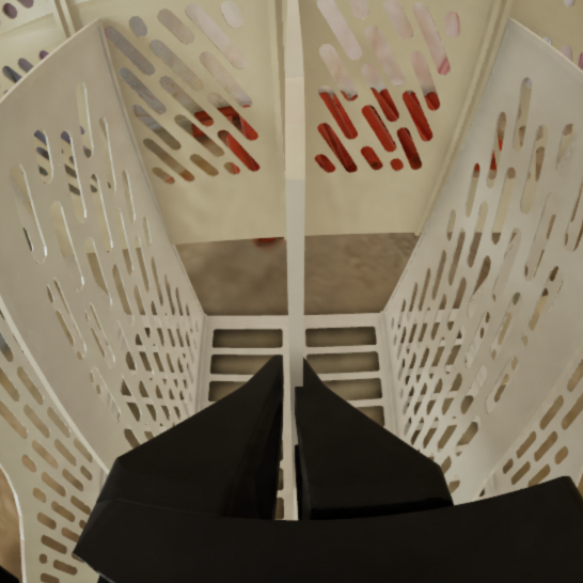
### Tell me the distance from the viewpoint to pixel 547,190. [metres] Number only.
0.086

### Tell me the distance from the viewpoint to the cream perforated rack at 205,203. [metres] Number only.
0.179

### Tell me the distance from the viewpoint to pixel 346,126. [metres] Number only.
0.450

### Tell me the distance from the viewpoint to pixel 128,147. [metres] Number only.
0.134

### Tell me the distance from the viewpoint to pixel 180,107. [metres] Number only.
0.127

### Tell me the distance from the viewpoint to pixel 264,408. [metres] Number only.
0.066

